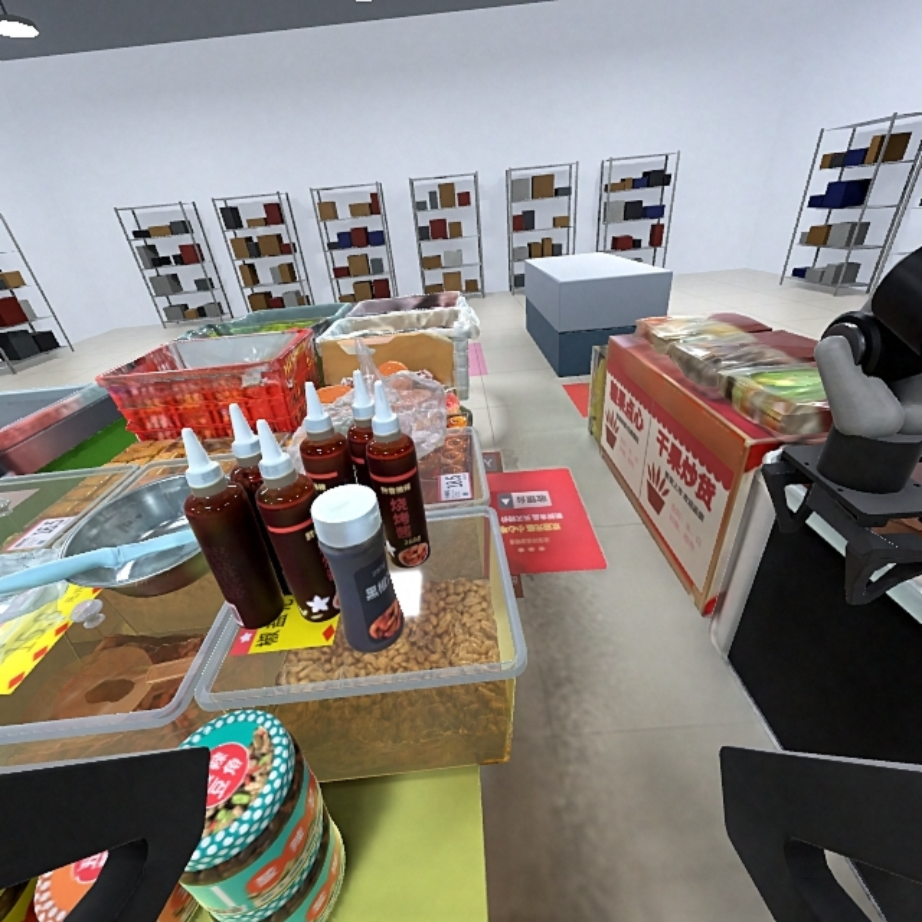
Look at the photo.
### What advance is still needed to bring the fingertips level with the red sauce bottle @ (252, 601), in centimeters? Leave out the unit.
35

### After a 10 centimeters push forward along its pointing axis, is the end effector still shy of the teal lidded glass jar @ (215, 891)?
yes

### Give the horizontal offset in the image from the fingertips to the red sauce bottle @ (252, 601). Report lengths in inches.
8 left

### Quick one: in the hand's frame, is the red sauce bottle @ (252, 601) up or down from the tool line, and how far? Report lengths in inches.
1 down

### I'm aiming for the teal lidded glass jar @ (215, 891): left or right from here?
left

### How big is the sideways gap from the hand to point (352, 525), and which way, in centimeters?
8 left

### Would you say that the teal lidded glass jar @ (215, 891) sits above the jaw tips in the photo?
no

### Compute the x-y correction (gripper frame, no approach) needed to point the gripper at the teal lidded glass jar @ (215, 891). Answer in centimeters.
17 left, then 20 down

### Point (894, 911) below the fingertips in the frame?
yes

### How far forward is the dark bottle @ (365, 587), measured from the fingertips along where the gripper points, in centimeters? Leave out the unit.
29

